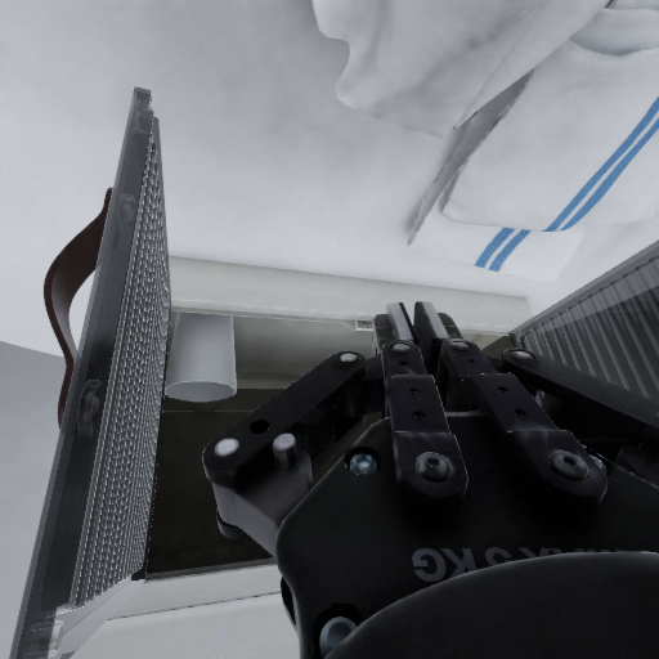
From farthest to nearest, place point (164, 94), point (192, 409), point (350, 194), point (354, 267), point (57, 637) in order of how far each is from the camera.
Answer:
point (192, 409) > point (354, 267) > point (350, 194) > point (164, 94) > point (57, 637)

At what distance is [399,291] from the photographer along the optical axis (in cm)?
41.4

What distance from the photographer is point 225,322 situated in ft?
1.238

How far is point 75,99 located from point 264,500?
250mm

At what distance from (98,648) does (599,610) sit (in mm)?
288

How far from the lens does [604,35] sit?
0.526 feet

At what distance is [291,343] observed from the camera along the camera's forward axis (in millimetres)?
523

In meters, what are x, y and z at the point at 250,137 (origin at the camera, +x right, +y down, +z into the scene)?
(-0.051, -0.125, 0.246)

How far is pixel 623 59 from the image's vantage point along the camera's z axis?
16.6 centimetres

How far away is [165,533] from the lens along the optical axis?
489 mm

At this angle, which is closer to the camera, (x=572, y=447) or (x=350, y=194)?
(x=572, y=447)

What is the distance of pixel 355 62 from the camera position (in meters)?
0.157

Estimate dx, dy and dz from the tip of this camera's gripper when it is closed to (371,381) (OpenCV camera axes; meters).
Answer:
(-0.021, 0.019, -0.051)

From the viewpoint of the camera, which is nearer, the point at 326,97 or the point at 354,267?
the point at 326,97

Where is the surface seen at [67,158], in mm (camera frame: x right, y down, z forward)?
(-171, -112, 249)

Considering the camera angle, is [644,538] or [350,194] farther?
[350,194]

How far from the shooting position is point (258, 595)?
9.98 inches

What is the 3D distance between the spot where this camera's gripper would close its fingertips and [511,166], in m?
0.143

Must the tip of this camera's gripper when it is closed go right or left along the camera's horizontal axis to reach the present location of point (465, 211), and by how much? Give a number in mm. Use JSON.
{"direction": "right", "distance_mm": 62}

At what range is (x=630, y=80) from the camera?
0.187m

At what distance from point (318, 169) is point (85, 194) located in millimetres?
170

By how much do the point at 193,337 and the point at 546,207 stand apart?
304 mm

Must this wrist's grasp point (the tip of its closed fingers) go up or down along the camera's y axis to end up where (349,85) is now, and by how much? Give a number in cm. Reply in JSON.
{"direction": "up", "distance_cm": 9.4}

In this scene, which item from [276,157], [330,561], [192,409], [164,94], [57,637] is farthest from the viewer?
[192,409]

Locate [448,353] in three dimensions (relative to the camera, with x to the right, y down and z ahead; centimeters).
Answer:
(3.8, 0.8, 12.2)

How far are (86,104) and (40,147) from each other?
5.0 cm
